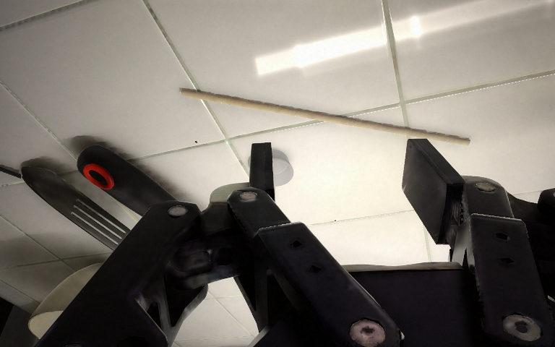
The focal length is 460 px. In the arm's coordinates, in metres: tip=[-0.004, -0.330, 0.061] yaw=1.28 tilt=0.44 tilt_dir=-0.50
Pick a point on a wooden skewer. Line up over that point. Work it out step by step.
Wooden skewer: pixel (227, 100)
Spot straight below the gripper: (330, 21)
Gap right in the picture: about -0.056 m
Gap up in the picture: about -0.053 m
Picture right, in the arm's axes = (cos(yaw), sin(yaw)) = (cos(1.28), sin(1.28)) = (0.287, 0.958)
Picture up, in the arm's axes = (-sin(yaw), cos(yaw)) = (-0.958, 0.287)
Move = gap right * picture right + gap up * picture up = -0.056 * (0.287, 0.958) + (-0.053) * (-0.958, 0.287) = (0.035, -0.069) m
Target = tip + move = (-0.004, -0.330) + (0.035, -0.069) = (0.031, -0.399) m
Length of the move = sqrt(0.035^2 + (-0.069)^2) = 0.077 m
Already lined up (within 0.02 m)? 0.077 >= 0.02, so no
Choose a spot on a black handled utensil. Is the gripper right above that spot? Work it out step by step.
Black handled utensil: pixel (110, 175)
Spot straight below the gripper: (330, 21)
Gap right in the picture: about -0.135 m
Gap up in the picture: about -0.109 m
Picture right, in the arm's axes = (cos(yaw), sin(yaw)) = (cos(1.28), sin(1.28)) = (0.287, 0.958)
Picture up, in the arm's axes = (-sin(yaw), cos(yaw)) = (-0.958, 0.287)
Move = gap right * picture right + gap up * picture up = -0.135 * (0.287, 0.958) + (-0.109) * (-0.958, 0.287) = (0.066, -0.161) m
Target = tip + move = (-0.004, -0.330) + (0.066, -0.161) = (0.062, -0.491) m
Length of the move = sqrt(0.066^2 + (-0.161)^2) = 0.174 m
Lined up (within 0.02 m)? 0.174 >= 0.02, so no
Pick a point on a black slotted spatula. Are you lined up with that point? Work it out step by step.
Black slotted spatula: pixel (56, 196)
Spot straight below the gripper: (330, 21)
Gap right in the picture: about -0.189 m
Gap up in the picture: about -0.147 m
Picture right, in the arm's axes = (cos(yaw), sin(yaw)) = (cos(1.28), sin(1.28)) = (0.287, 0.958)
Picture up, in the arm's axes = (-sin(yaw), cos(yaw)) = (-0.958, 0.287)
Move = gap right * picture right + gap up * picture up = -0.189 * (0.287, 0.958) + (-0.147) * (-0.958, 0.287) = (0.087, -0.223) m
Target = tip + move = (-0.004, -0.330) + (0.087, -0.223) = (0.083, -0.553) m
Length of the move = sqrt(0.087^2 + (-0.223)^2) = 0.239 m
Lined up (within 0.02 m)? 0.239 >= 0.02, so no
